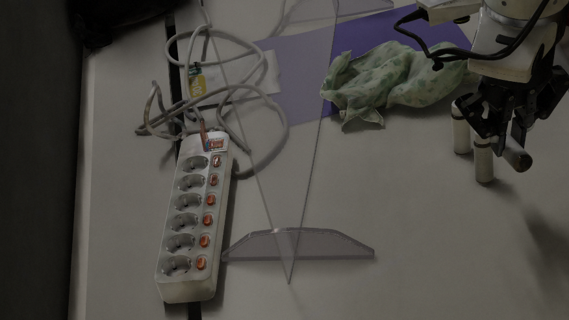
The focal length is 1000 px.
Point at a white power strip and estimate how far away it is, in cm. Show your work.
Pixel: (175, 272)
Opposite edges: (167, 209), (225, 217)
Apparent size = √((225 − 167)² + (217 − 209)²) = 59 px
Physical size ≈ 7.7 cm
Depth = focal length × physical size / apparent size = 1000 × 7.7 / 59 = 130.5 cm
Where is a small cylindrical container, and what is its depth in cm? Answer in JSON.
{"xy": [511, 148], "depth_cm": 116.7}
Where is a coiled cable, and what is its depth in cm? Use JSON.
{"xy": [171, 115], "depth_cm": 152.2}
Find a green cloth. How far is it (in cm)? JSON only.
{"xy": [373, 89], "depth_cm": 143.8}
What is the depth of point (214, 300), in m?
1.23
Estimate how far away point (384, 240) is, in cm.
125.8
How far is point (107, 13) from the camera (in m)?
1.77
